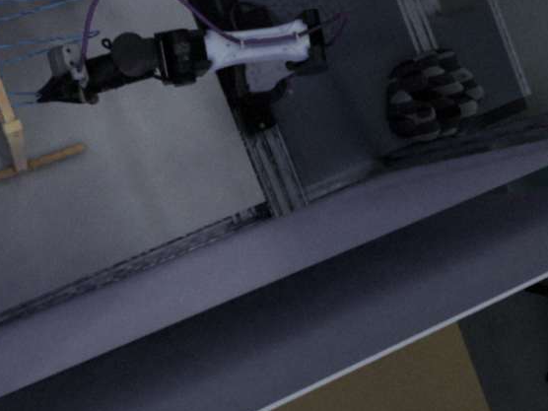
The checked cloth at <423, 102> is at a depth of 1.77 metres.
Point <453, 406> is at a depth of 1.87 metres.
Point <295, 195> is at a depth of 1.77 metres.
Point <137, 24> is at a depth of 1.68 metres.
